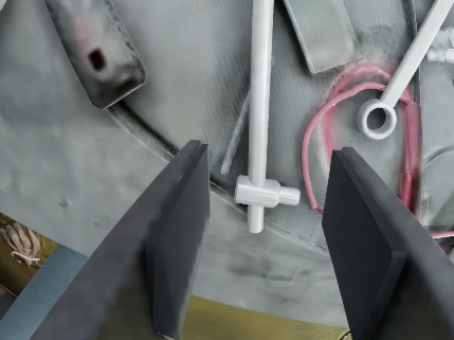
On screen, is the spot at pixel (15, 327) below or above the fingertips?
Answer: below
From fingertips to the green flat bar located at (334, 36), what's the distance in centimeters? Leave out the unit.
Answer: 7.9
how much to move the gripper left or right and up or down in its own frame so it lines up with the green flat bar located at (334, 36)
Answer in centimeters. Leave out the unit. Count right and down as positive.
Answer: [3.1, -5.0]
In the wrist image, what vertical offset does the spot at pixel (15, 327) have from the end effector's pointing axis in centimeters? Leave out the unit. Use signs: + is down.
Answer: 21.6
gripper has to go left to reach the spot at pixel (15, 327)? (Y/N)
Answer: Y
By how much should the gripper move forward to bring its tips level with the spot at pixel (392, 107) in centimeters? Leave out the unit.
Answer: 5.4
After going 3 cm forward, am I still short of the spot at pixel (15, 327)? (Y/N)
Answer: Y
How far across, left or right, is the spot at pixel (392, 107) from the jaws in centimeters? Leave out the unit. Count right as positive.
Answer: 6.3
